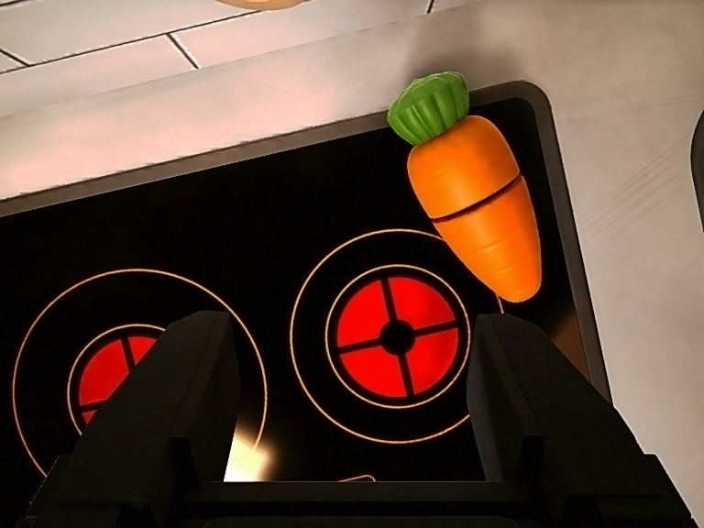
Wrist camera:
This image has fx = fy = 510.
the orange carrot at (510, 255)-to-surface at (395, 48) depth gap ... 3.0 cm.
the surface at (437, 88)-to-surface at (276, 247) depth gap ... 4.2 cm.
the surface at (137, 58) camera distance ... 19.1 cm.
